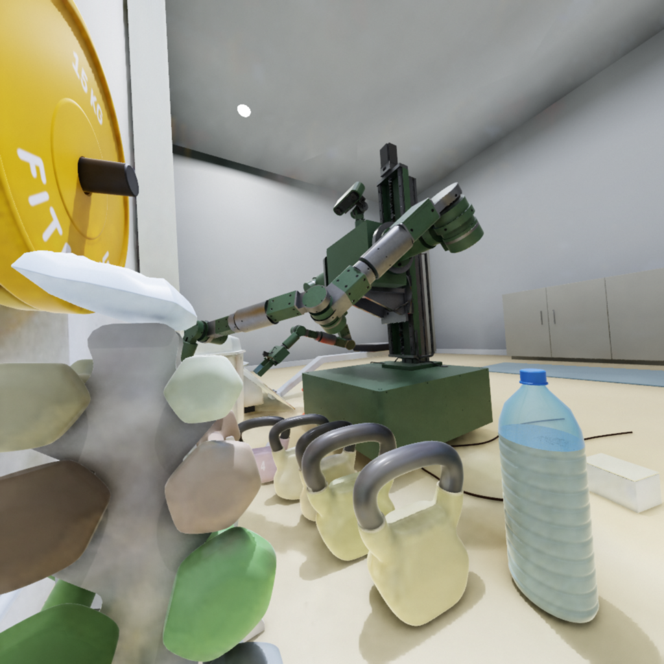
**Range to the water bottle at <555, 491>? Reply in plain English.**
12.2 in or so.

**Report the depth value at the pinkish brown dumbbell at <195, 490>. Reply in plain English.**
Around 7.3 in.

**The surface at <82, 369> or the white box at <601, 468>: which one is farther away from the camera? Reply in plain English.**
It's the white box at <601, 468>.

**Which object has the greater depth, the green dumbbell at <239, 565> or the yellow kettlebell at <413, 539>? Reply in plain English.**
The yellow kettlebell is more distant.

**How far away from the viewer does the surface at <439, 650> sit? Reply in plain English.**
About 11.4 in from the camera.

